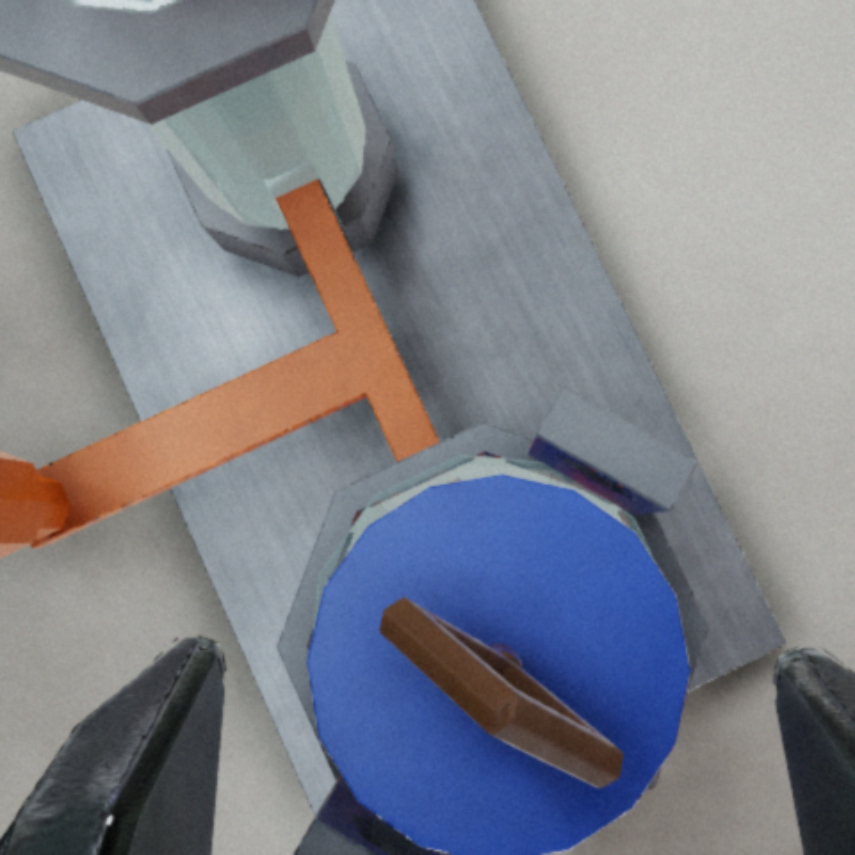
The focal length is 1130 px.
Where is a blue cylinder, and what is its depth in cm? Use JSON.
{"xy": [451, 647], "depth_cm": 8.5}
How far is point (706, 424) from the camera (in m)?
0.240
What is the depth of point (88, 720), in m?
0.092
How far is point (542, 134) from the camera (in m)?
0.245
